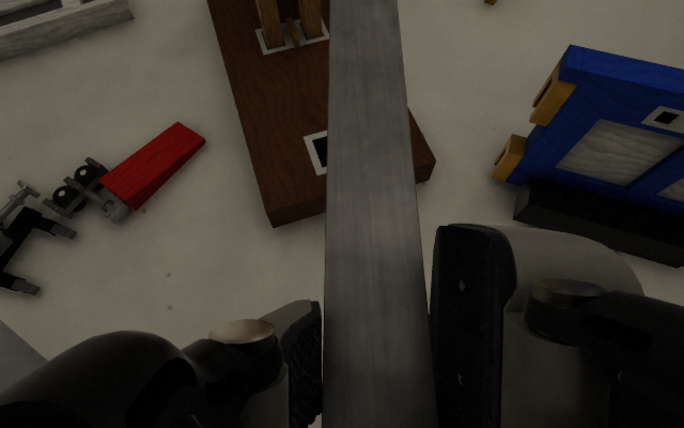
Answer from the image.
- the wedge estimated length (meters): 0.069
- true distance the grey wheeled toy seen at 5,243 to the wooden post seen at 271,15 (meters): 0.218
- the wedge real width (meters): 0.029
